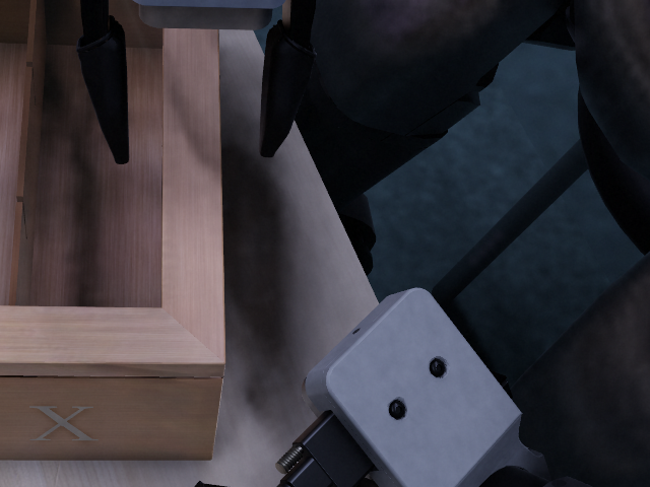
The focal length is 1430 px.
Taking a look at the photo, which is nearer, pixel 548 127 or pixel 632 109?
pixel 632 109

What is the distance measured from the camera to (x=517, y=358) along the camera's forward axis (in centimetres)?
136.5

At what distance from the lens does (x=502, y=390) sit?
456 millimetres

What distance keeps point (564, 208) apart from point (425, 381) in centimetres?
104.9

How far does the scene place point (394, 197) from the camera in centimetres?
144.9

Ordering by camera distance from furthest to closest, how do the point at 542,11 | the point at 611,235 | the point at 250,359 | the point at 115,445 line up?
the point at 611,235, the point at 542,11, the point at 250,359, the point at 115,445

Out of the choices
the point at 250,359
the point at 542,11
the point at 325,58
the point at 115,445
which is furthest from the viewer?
the point at 325,58

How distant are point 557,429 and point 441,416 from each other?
0.227m

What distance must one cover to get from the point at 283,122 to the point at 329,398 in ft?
0.446

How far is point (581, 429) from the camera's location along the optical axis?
2.123 feet

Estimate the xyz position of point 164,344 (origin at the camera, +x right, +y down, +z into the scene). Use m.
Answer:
(-0.059, 0.037, 0.528)

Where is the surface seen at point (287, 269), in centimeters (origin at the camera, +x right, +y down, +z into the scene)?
(-1.7, 1.2, 65.4)

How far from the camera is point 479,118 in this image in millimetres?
1518

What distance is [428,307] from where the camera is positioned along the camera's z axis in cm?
44.9

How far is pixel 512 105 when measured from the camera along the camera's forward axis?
1.533m

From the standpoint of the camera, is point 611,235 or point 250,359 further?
point 611,235

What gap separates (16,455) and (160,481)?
60 millimetres

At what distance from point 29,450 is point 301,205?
0.576ft

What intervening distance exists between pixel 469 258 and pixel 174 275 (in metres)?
0.793

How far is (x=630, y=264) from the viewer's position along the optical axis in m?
1.440

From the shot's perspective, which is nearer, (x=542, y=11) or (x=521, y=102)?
(x=542, y=11)

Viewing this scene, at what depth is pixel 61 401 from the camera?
0.545 m

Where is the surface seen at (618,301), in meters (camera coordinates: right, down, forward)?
(0.131, 0.026, 0.641)
